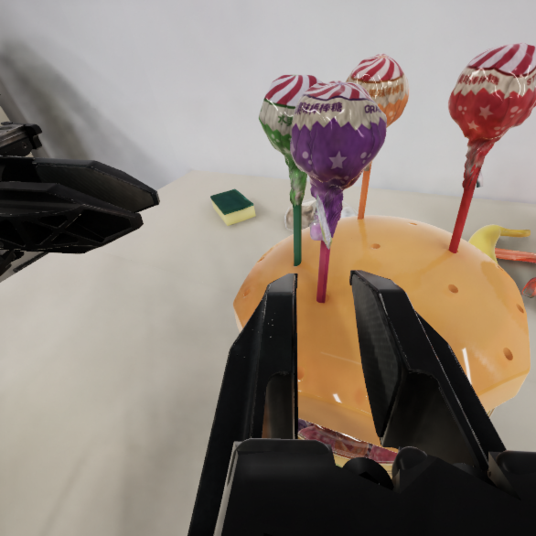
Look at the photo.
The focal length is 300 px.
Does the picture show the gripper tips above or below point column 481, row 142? below
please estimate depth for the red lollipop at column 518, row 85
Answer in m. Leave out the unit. 0.093
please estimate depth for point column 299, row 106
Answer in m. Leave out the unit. 0.080
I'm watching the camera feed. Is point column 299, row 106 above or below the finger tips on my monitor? above
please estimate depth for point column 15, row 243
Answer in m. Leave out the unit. 0.121
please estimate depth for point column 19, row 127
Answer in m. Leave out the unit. 0.157
